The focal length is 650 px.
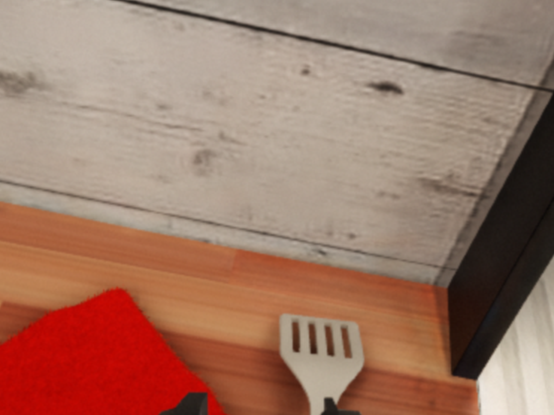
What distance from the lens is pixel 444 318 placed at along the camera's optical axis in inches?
11.48

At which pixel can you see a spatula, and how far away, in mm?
(315, 381), 245 mm

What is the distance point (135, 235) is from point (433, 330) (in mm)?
140

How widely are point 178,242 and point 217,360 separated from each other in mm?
62

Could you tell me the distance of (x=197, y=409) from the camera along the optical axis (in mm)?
164

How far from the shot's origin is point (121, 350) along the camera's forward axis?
10.06 inches

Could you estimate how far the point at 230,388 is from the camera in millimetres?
257

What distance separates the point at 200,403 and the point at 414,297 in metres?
0.154

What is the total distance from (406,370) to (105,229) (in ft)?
0.481

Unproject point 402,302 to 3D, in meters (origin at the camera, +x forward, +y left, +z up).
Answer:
(0.295, -0.057, -0.043)

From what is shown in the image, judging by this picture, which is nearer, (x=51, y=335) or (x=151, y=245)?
(x=51, y=335)

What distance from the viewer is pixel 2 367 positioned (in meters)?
0.245

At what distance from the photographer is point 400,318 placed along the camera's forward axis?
0.289m

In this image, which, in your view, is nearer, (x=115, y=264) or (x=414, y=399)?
(x=414, y=399)

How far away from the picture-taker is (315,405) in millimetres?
240

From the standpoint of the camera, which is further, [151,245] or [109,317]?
[151,245]

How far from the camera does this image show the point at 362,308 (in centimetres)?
29.0

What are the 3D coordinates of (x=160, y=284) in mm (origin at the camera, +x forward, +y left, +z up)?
(285, 49, -33)
